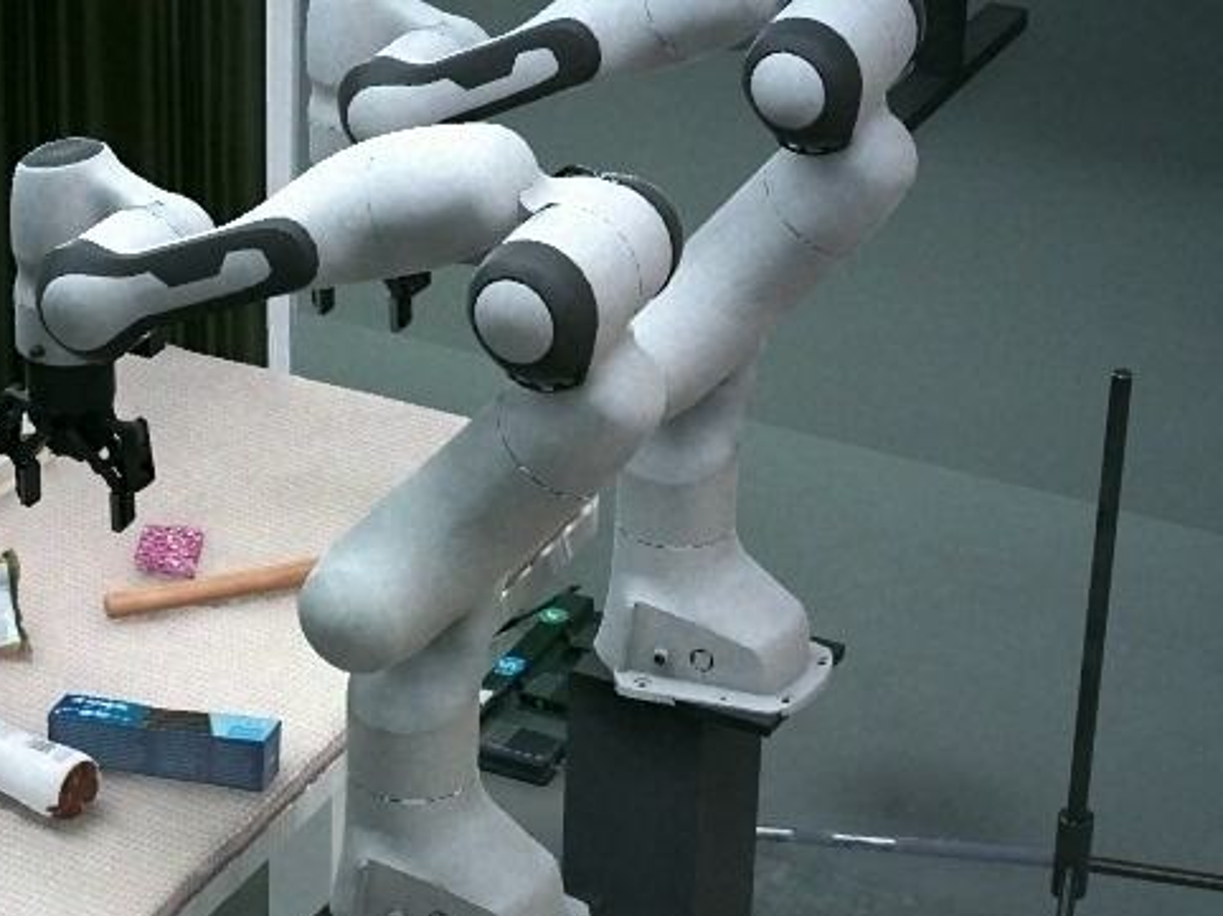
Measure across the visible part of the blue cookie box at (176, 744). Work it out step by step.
Actual size ~ 20.9 cm
Endpoints: (48, 728), (279, 757)
Size in the image = sqrt((279 - 48)**2 + (757 - 728)**2) = 233 px
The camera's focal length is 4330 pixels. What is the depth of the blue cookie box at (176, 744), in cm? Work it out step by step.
Depth = focal length * actual size / size in the image = 4330 * 20.9 / 233 = 388.4 cm
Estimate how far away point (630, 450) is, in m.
3.345
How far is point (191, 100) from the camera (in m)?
4.633
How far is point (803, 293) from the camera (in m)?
3.800
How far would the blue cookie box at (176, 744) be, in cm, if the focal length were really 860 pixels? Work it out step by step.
Depth = focal length * actual size / size in the image = 860 * 20.9 / 233 = 77.1 cm
